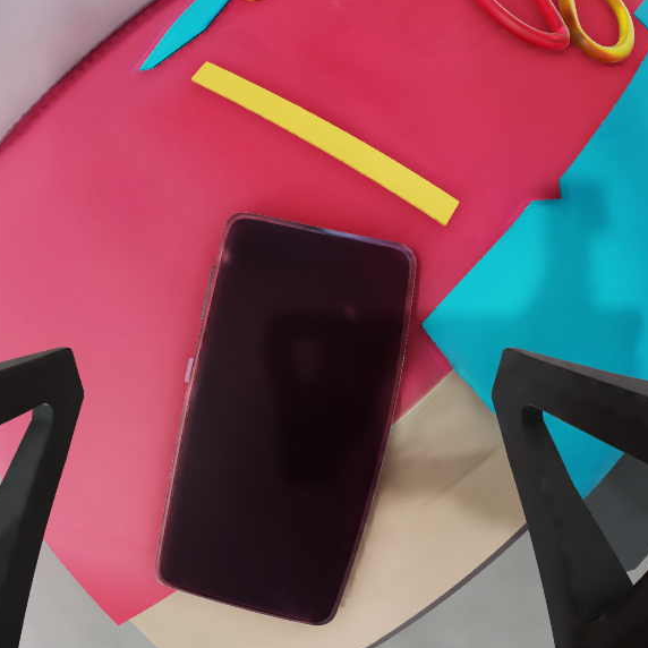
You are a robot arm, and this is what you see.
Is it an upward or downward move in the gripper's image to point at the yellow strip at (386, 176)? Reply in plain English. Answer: Up from the camera's view.
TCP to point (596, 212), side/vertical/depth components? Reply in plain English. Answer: To get to point (596, 212): 0.144 metres right, 0.021 metres up and 0.088 metres forward.
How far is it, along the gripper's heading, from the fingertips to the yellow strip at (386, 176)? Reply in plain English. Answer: Looks like 0.103 metres.
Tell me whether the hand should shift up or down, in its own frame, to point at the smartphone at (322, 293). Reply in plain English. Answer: For pointing at the smartphone at (322, 293), the required vertical shift in gripper coordinates is down.
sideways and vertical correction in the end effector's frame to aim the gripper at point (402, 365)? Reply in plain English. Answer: Aligning the claw with point (402, 365) in the gripper frame takes 0.044 metres right and 0.036 metres down.
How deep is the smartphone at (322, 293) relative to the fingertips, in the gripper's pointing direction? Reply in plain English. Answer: 0.073 metres ahead.
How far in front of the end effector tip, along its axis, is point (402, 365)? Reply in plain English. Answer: 0.058 metres or so.
